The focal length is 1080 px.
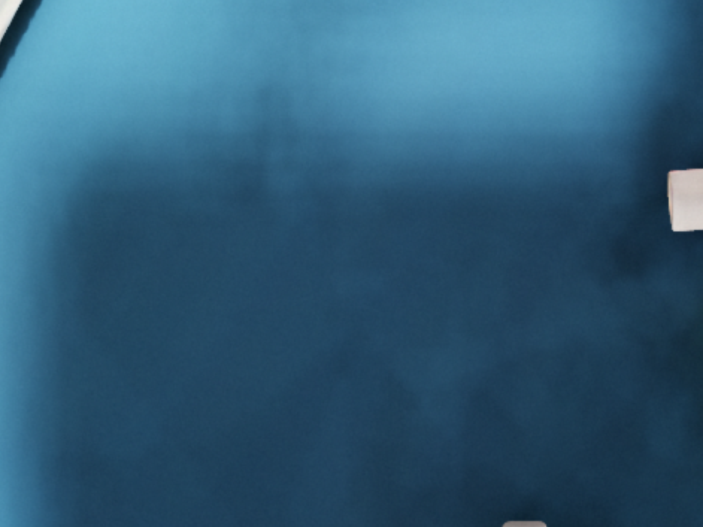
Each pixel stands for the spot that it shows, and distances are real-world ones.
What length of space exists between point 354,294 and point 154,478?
26 millimetres

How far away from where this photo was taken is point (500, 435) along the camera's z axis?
9.4cm

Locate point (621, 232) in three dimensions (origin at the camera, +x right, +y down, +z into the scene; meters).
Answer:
(0.022, -0.003, 0.088)

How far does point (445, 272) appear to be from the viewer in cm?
9.2

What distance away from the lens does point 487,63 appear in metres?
0.088

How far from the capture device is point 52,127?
0.098m

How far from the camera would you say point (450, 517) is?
0.315ft

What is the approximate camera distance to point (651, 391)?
9.0cm

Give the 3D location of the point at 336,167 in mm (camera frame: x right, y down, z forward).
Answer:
(-1, -8, 93)

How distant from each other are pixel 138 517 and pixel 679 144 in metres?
0.060

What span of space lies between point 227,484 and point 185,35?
4.0 centimetres

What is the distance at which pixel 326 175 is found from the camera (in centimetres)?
9.3

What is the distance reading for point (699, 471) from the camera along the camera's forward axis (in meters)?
0.090

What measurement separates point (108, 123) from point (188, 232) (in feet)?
0.039

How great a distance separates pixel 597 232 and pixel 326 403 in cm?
2.8

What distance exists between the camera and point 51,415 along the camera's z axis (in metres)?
0.103

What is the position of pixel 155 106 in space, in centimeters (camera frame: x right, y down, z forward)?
(-1.7, -1.4, 9.5)

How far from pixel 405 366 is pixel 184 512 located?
26 millimetres
